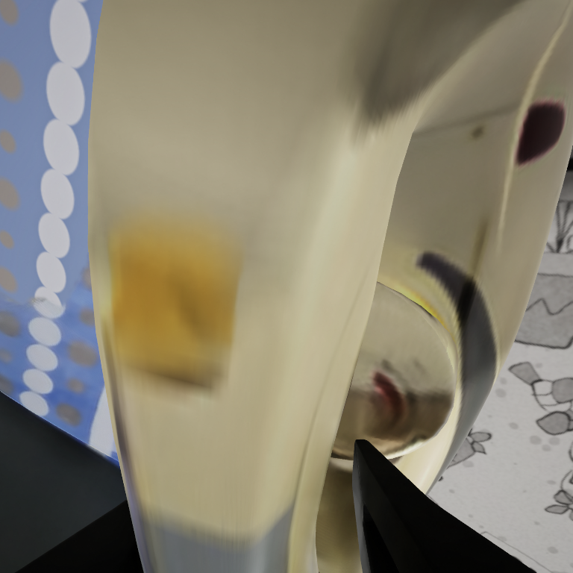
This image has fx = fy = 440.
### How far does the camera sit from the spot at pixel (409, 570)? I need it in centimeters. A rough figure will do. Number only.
7

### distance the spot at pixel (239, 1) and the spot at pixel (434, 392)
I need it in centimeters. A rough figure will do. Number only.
9

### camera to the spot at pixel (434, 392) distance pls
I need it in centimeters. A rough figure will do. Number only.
11

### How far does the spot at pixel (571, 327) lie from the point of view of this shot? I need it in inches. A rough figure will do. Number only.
8

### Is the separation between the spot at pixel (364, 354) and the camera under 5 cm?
no

